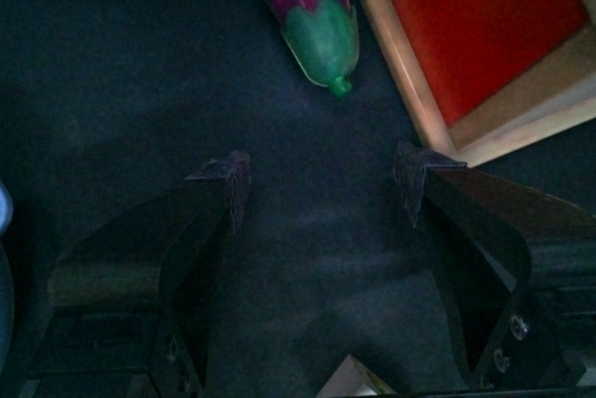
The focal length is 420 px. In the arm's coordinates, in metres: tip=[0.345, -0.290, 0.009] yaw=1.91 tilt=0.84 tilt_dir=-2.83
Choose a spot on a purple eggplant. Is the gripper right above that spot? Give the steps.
Purple eggplant: pixel (311, 43)
Where the gripper would land: (317, 165)
Gap right in the picture ≈ -0.002 m
Gap up in the picture ≈ 0.040 m
Picture right, in the arm's axes = (cos(yaw), sin(yaw)) = (cos(1.91), sin(1.91)) = (-0.333, 0.943)
Picture up, in the arm's axes = (-sin(yaw), cos(yaw)) = (-0.943, -0.333)
Move = gap right * picture right + gap up * picture up = -0.002 * (-0.333, 0.943) + 0.040 * (-0.943, -0.333) = (-0.037, -0.015) m
New position = tip + move = (0.345, -0.290) + (-0.037, -0.015) = (0.308, -0.305) m
Distance to move = sqrt((-0.037)^2 + (-0.015)^2) = 0.040 m
Lined up (within 0.02 m)? 0.040 >= 0.02, so no
